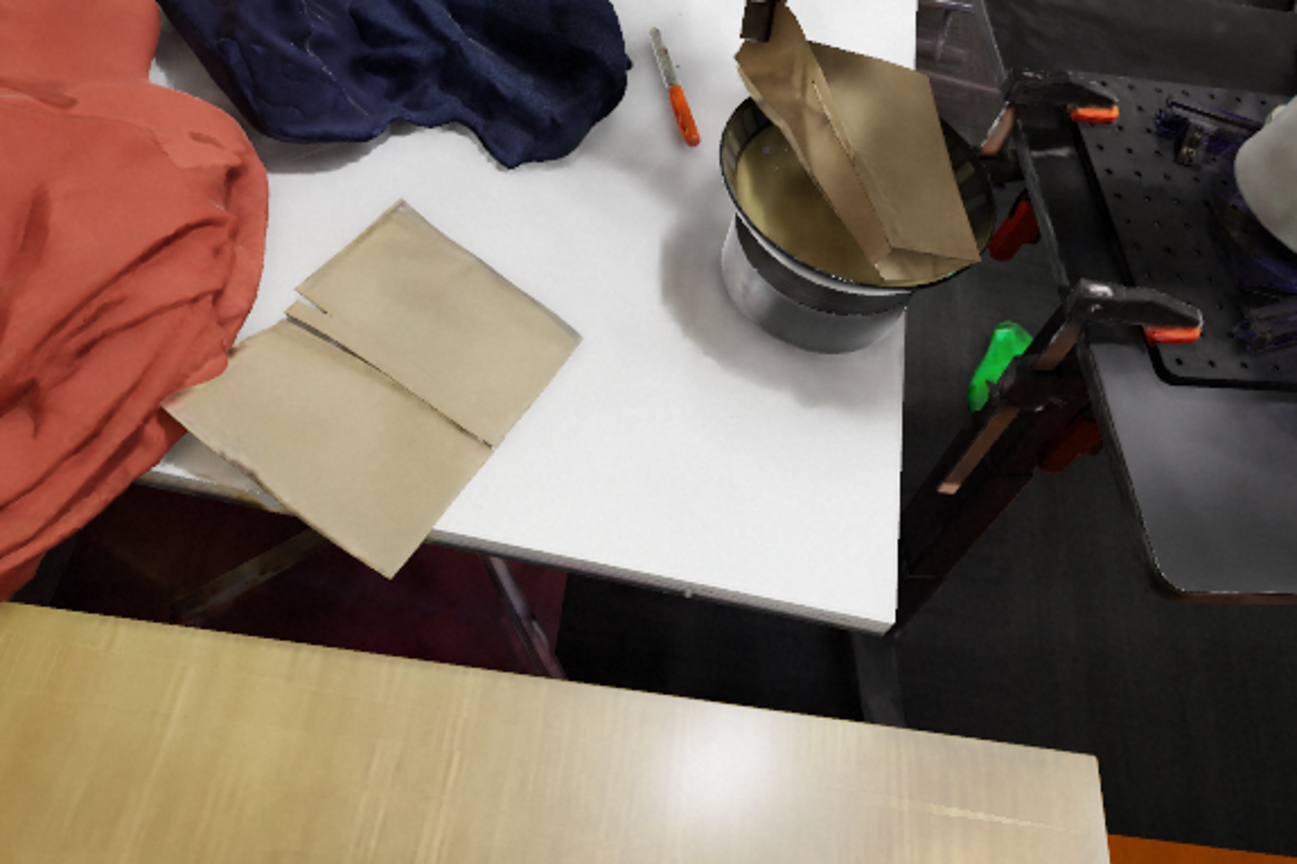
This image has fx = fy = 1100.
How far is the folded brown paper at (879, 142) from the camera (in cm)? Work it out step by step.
True size: about 22.0 cm
Opposite edges: (779, 2), (967, 265)
Apparent size = sqrt((967 - 779)^2 + (265 - 2)^2) = 323 px
Distance from the camera = focal length * true size / apparent size = 1100 * 22.0 / 323 = 74.9 cm
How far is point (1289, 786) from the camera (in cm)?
150.6
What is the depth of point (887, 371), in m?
0.81
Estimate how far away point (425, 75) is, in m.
0.83
